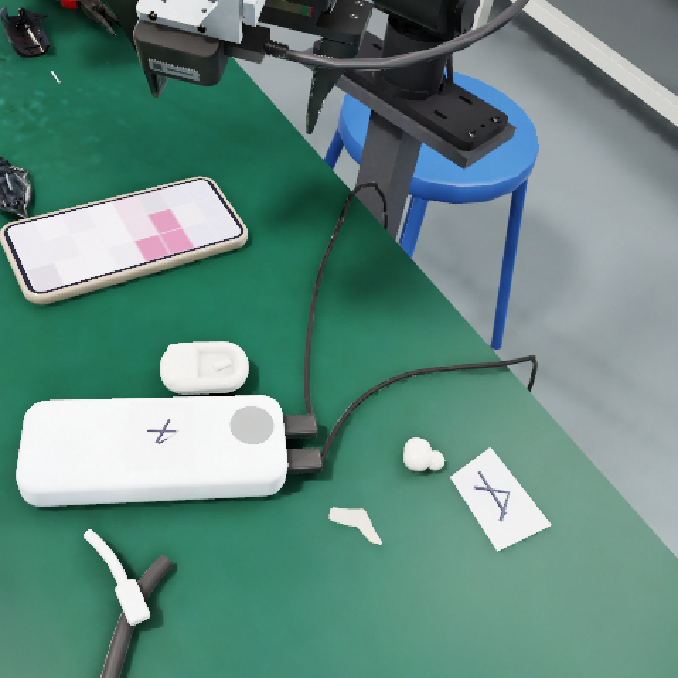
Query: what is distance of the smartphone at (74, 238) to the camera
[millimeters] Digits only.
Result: 581
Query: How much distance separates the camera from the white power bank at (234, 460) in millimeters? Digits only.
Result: 466
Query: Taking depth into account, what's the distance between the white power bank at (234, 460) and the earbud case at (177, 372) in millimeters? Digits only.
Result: 76
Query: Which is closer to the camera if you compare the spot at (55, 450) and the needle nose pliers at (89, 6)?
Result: spot at (55, 450)
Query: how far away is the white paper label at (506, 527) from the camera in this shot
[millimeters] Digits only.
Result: 492
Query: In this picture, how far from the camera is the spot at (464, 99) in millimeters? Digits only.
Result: 748
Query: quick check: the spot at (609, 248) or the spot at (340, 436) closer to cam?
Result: spot at (340, 436)
